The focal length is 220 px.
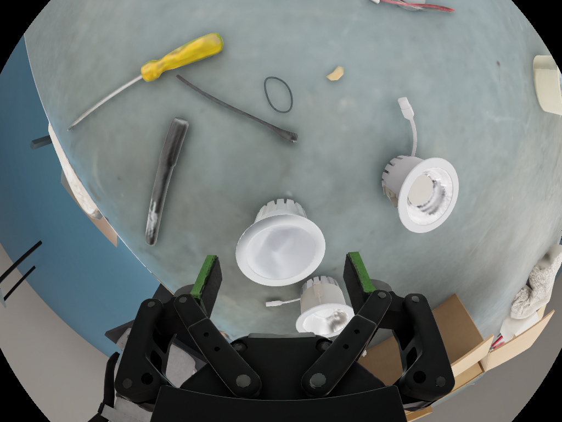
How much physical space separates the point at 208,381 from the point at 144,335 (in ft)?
0.13

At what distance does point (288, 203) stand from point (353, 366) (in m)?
0.14

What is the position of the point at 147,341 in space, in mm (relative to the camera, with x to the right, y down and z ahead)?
(-63, 61, 74)

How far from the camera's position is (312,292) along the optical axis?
22.1cm

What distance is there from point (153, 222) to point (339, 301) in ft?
0.70

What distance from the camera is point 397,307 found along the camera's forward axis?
9.4cm

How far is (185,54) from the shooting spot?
129 millimetres

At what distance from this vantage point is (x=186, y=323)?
8.6cm

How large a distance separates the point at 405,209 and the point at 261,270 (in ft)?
0.41

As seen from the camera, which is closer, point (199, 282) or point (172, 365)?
point (199, 282)

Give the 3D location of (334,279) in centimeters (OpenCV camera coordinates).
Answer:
(6.4, 8.2, 24.3)

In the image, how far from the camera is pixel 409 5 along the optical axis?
10.8 cm

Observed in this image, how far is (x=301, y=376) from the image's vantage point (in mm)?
65

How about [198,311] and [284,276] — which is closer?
[198,311]

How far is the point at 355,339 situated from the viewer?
0.07 metres

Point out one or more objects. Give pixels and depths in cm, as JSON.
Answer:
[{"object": "white light fixture", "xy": [293, 246], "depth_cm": 17.8}, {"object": "white led fixture", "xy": [431, 184], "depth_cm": 15.5}, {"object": "dark grey rod", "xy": [153, 229], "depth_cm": 20.4}, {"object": "yellow screwdriver", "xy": [209, 48], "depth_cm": 12.9}, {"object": "dark grey strip", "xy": [285, 133], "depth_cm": 16.7}]

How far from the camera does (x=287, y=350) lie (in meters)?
0.08

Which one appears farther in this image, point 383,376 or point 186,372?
point 186,372
